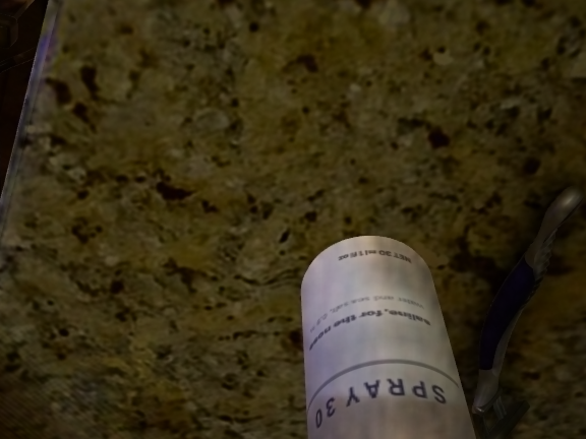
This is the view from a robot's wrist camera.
Quick one: depth of the shaving razor located at (528, 268)?
Answer:
29.4 centimetres
Which of pixel (279, 241) and pixel (57, 50) is at the greater distance from the camera?
Answer:
pixel (279, 241)
Camera-to-pixel (138, 272) range?
Answer:
31.6 centimetres
